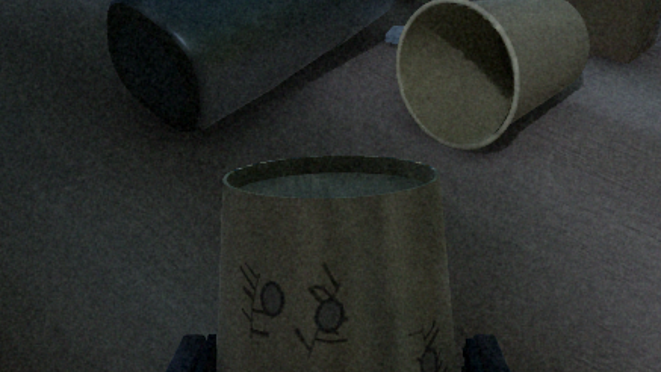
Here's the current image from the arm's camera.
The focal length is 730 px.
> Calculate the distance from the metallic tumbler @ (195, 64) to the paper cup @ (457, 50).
14.3 centimetres
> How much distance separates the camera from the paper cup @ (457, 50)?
39.4 centimetres
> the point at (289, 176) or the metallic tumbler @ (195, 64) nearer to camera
the point at (289, 176)
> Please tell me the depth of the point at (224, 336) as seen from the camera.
17.5 centimetres
